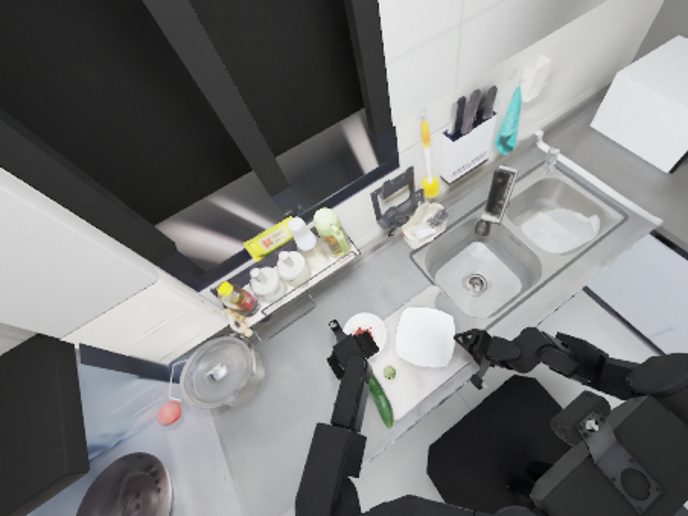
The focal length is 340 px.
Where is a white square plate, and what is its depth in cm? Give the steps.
Position in the image: (419, 347)
Opposite edges: (425, 307), (425, 366)
Size in the image = 366 − 307 = 59 px
Actual size ≈ 18.3 cm
Distance = focal length × actual size / size in the image = 340 × 18.3 / 59 = 105.5 cm
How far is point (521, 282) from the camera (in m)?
1.360
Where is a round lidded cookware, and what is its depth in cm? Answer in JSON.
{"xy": [226, 358], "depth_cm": 104.9}
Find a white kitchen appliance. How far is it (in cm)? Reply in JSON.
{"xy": [675, 108], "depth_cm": 115.8}
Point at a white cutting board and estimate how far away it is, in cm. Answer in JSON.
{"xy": [401, 394], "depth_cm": 103.4}
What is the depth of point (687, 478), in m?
0.516
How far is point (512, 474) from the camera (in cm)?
132.5
